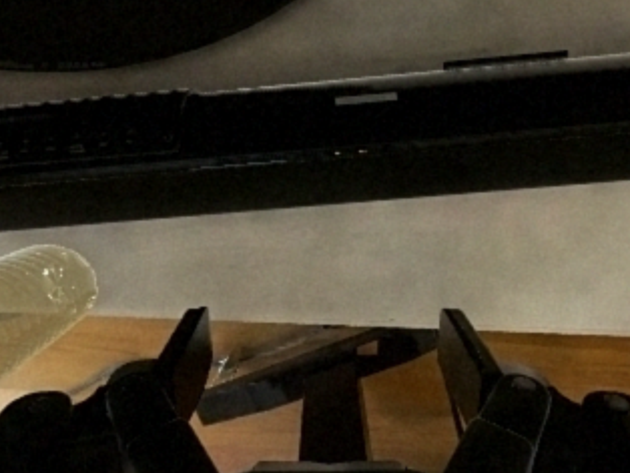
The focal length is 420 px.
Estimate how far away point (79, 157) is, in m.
0.199
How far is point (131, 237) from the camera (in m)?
0.298
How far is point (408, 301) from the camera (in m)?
0.304
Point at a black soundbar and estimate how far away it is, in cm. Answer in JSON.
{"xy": [115, 145], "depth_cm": 19.9}
